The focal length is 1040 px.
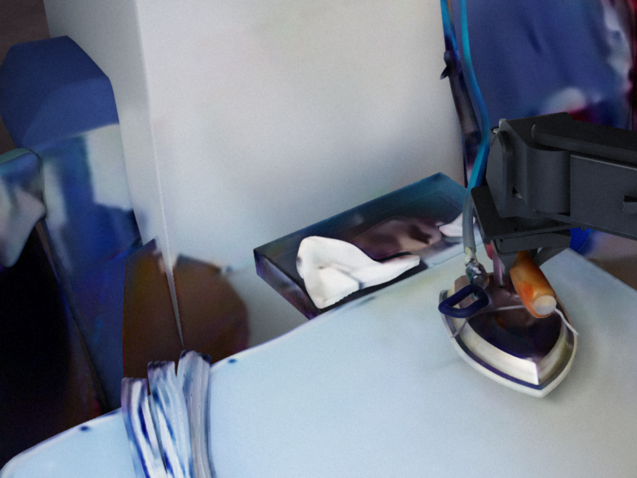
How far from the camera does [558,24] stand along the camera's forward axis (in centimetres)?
269.7

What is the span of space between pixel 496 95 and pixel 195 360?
1.642 meters

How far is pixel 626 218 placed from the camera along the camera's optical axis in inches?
33.31

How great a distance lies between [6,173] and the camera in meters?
1.751

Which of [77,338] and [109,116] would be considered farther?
[77,338]

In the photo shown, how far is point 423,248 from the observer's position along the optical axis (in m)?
1.352

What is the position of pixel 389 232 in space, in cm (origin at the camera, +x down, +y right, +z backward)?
(-0.8, 9.4, -137.9)

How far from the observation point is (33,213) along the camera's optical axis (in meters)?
1.814

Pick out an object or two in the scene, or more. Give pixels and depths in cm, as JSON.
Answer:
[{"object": "crumpled white cloth", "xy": [325, 259], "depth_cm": 131.6}]

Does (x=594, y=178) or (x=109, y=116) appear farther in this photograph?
(x=109, y=116)

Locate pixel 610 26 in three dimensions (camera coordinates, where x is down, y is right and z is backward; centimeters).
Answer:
(-56.2, 77.0, -276.5)

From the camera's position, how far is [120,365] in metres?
1.954

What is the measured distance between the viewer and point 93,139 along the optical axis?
1751 millimetres

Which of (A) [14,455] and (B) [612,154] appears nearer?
(B) [612,154]

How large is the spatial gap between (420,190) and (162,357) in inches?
22.22

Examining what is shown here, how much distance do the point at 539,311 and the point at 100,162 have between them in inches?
38.07

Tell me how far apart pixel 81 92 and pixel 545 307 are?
0.974 meters

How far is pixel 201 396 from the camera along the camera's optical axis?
3.703ft
